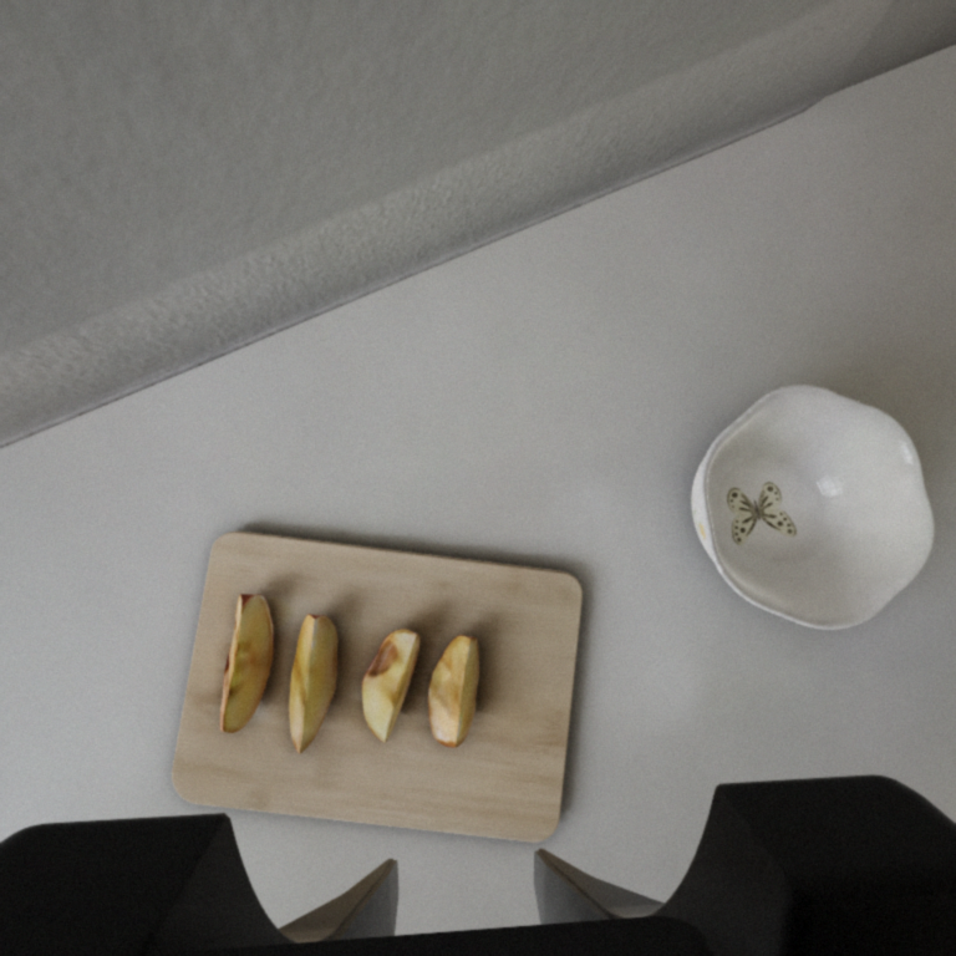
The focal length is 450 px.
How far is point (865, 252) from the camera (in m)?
0.30
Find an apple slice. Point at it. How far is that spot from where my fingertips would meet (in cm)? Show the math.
Where the fingertips would meet: pixel (466, 869), depth ≈ 12.7 cm
Apple slice: pixel (446, 697), depth ≈ 24.9 cm
Ahead = object depth - fingertip depth = 24.9 - 12.7 = 12.2 cm
Right of the fingertips ≈ -1.4 cm
Down from the fingertips ≈ 1.2 cm
Distance = √(ahead² + right² + down²) = √(12.2² + (-1.4)² + 1.2²) = 12.3 cm
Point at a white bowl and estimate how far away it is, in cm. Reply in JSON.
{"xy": [789, 492], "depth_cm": 28.1}
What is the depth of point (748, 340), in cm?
29.6
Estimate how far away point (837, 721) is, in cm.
27.6
